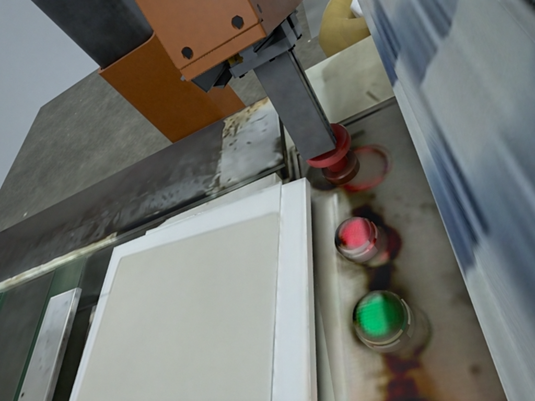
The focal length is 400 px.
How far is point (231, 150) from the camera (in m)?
0.407
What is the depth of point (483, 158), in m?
0.106
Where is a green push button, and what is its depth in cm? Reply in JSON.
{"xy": [384, 323], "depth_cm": 21.6}
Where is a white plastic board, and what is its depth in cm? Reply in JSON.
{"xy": [290, 332], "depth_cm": 23.1}
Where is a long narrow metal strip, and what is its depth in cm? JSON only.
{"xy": [58, 315], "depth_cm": 36.2}
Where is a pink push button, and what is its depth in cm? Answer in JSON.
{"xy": [359, 235], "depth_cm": 25.4}
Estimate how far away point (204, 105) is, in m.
0.790
